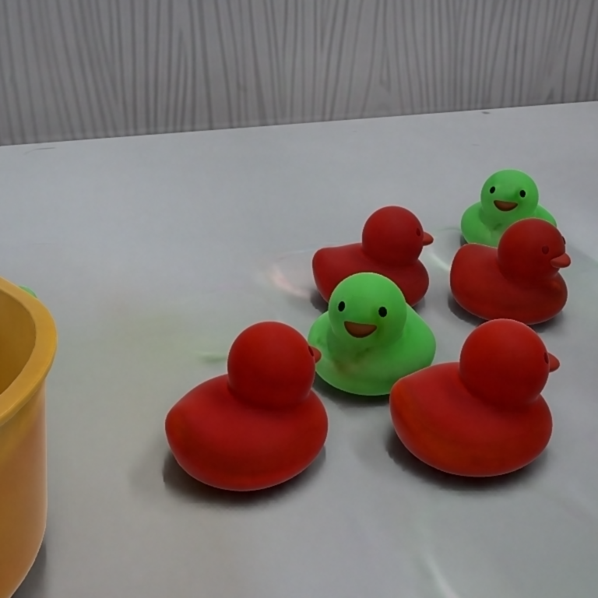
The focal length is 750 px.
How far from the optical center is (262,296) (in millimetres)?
345

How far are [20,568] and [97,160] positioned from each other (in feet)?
1.29

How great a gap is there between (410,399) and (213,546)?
0.242ft

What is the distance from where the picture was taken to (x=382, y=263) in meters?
0.32

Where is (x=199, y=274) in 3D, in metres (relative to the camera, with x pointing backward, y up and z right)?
(-0.365, 0.012, -0.048)

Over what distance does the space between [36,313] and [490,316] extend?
19.4 cm

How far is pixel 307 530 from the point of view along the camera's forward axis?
0.702ft

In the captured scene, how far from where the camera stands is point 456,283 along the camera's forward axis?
12.85 inches

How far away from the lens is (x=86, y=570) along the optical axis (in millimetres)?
201

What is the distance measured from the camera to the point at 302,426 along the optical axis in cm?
22.8

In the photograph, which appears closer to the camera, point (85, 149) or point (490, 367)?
point (490, 367)

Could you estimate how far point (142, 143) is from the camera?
0.57 metres

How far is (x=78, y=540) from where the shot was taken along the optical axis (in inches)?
8.28

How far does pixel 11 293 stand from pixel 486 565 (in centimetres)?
14.6

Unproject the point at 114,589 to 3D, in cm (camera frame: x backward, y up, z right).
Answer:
(-19.5, -7.5, -4.8)

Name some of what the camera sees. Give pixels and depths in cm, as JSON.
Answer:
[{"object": "red rubber duck", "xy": [450, 408], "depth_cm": 23.0}]

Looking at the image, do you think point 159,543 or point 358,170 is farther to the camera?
point 358,170

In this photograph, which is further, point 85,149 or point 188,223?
point 85,149
